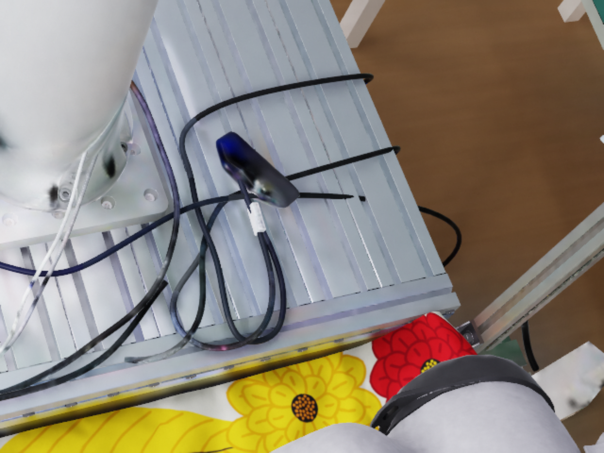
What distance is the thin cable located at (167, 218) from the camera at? 1156 millimetres
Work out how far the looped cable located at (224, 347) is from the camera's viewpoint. 1125 millimetres
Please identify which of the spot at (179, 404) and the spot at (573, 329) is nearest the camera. The spot at (179, 404)
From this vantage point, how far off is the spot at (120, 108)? 1074 millimetres
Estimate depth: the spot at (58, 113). 1016 millimetres
